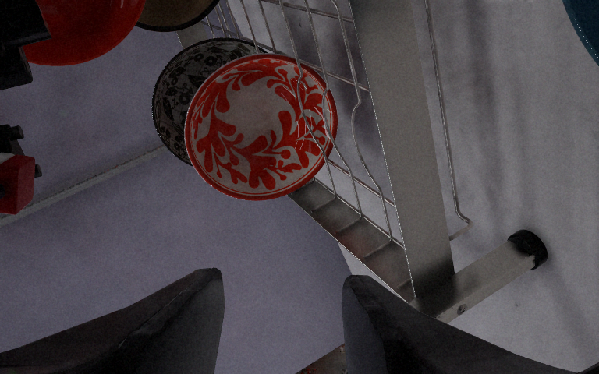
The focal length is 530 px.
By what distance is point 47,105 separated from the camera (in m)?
0.589

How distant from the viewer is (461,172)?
35.0cm

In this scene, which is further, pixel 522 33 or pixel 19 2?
pixel 522 33

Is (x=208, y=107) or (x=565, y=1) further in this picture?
(x=208, y=107)

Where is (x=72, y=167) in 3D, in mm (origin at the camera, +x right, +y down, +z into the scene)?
(-258, -23, 600)

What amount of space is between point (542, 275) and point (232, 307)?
428 mm

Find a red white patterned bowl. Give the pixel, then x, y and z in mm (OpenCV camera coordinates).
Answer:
(250,114), at (-39, -58, 426)

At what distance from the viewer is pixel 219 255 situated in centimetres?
65.9

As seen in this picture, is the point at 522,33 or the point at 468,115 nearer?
the point at 522,33

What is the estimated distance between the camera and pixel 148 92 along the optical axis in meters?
0.620

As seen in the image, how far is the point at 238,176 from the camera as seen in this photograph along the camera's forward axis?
1.378 ft

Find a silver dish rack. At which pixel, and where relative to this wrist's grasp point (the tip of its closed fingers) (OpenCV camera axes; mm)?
(390, 47), offset (44, -80, 111)

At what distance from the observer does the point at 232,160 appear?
42.5 cm

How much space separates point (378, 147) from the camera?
442mm

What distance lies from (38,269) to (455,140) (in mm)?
488

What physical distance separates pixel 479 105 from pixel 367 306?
240mm

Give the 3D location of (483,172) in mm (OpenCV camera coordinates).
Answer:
(115, -9, 328)

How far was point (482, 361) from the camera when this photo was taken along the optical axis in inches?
2.43

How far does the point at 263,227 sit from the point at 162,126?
25.6cm
